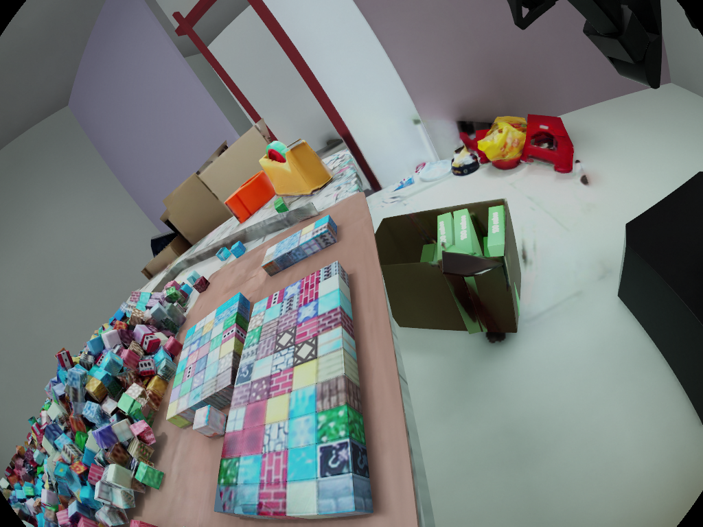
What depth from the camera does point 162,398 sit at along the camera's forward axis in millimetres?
281

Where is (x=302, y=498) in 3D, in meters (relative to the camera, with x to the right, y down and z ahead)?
(-0.025, 0.118, 0.110)

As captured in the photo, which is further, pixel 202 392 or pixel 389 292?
pixel 389 292

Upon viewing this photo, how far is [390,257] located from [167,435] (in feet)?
3.00

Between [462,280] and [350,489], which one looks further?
[462,280]

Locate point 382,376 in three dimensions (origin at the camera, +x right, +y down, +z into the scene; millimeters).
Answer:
(20, 71, 171)

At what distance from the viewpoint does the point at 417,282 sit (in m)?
0.82

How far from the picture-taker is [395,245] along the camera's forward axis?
1.08 m

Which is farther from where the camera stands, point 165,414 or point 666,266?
point 666,266

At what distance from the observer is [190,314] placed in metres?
0.43

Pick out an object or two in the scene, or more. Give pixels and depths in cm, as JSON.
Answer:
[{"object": "patterned cube slab", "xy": [315, 401], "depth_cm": 15.6}]

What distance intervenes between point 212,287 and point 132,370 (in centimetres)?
21.0

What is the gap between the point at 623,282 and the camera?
0.56 m

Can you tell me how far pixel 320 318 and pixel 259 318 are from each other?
0.08 meters

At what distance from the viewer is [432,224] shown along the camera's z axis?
0.96 meters

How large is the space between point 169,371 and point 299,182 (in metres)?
0.41

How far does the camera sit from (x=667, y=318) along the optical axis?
0.38 meters

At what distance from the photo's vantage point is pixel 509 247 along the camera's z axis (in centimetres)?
69.2
